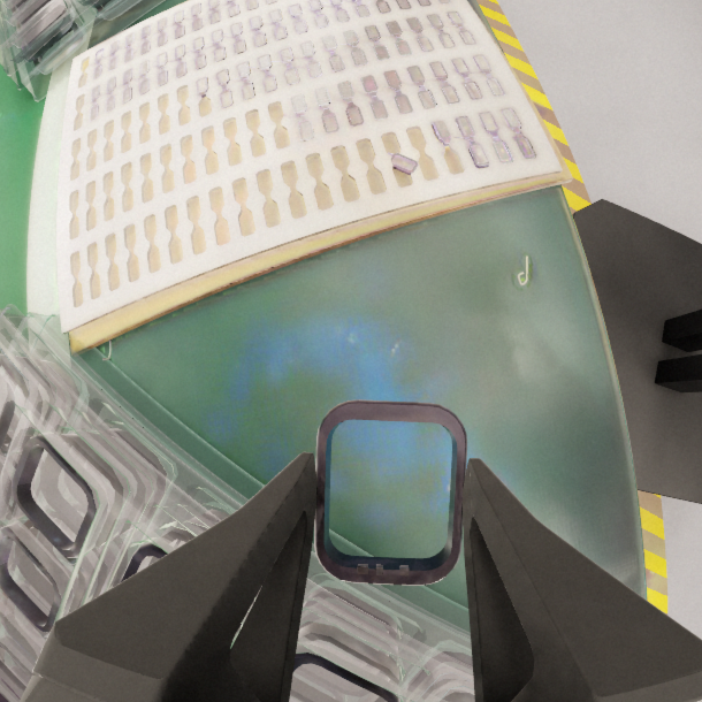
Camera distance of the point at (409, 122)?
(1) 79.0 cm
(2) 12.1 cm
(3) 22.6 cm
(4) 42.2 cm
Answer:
3
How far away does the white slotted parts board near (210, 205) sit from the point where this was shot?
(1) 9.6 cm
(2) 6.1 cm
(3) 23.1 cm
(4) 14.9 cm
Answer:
3
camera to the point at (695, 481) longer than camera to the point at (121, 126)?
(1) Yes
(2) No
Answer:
1
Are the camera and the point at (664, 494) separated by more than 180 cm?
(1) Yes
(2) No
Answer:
2
